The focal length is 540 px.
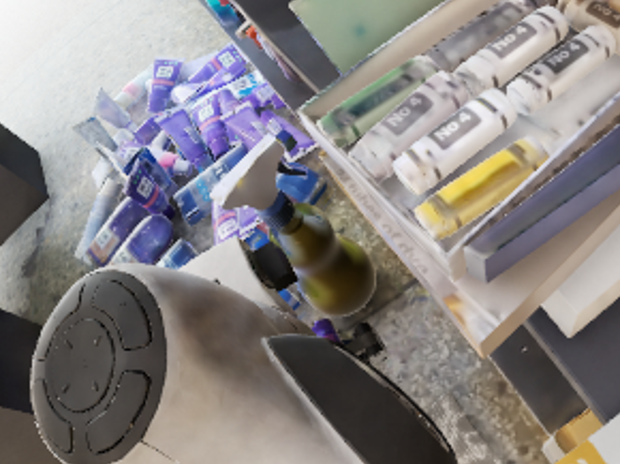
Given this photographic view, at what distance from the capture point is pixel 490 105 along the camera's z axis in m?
0.207

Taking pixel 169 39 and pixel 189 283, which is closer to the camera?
pixel 189 283

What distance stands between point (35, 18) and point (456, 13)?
145.7 centimetres

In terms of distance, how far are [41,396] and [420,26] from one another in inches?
8.85

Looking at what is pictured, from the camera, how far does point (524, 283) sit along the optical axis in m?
0.194

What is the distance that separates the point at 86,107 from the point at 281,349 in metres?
0.905

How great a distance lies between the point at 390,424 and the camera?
176 mm

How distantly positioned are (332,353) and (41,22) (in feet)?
4.753

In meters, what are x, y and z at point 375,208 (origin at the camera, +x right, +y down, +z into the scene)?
(0.028, -0.010, 0.232)

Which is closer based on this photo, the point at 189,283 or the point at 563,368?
the point at 189,283

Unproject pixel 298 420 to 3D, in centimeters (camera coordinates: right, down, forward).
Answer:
(-0.4, 6.2, 17.0)

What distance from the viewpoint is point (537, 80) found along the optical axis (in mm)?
206

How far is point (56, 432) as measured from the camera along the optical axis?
0.159m

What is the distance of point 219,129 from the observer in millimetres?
710

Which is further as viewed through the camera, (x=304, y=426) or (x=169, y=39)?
(x=169, y=39)

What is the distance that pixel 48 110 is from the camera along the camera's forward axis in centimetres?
101.4

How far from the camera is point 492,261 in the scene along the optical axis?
183mm
